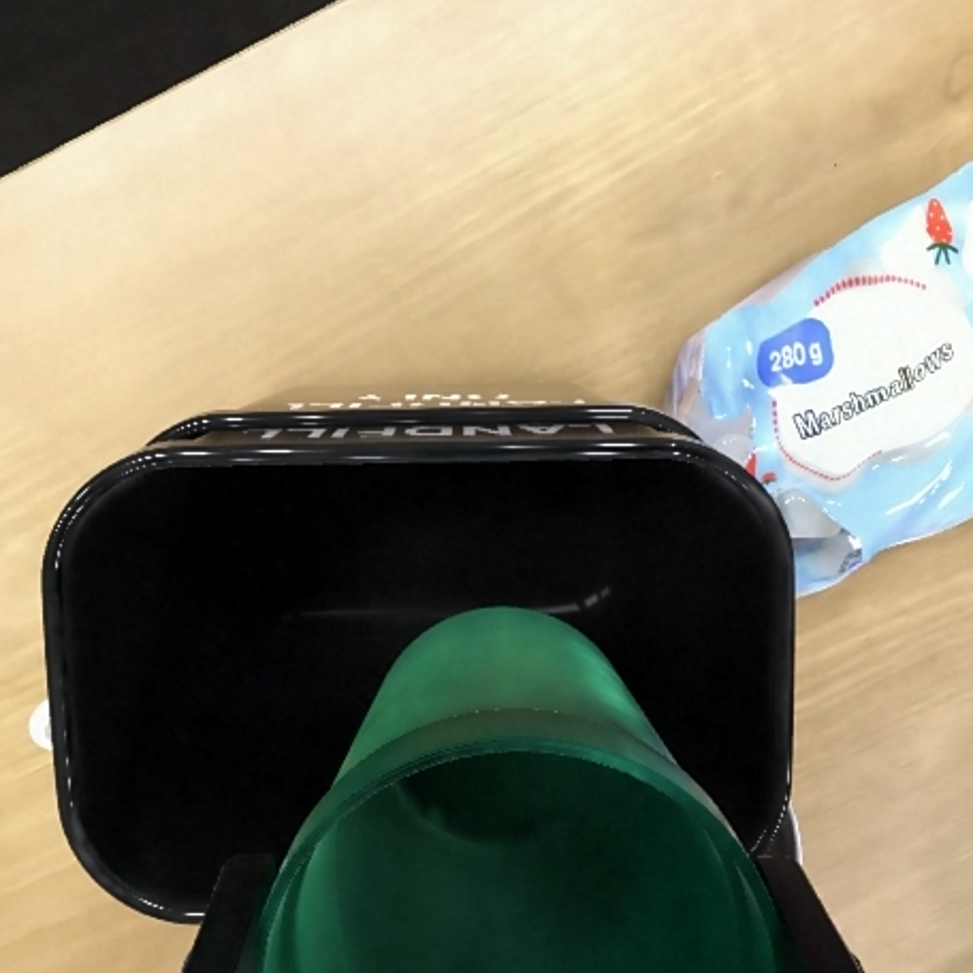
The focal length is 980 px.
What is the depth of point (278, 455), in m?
0.242
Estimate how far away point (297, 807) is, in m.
0.298
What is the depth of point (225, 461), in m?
0.243
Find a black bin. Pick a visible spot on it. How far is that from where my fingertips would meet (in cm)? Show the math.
Where the fingertips would meet: at (510, 880), depth ~ 15.8 cm
Black bin: at (370, 400), depth ~ 36.4 cm
Ahead = object depth - fingertip depth = 36.4 - 15.8 = 20.6 cm
Right of the fingertips ~ -4.4 cm
Down from the fingertips ~ -6.9 cm
Total distance = sqrt(ahead**2 + right**2 + down**2) = sqrt(20.6**2 + (-4.4)**2 + (-6.9)**2) = 22.2 cm
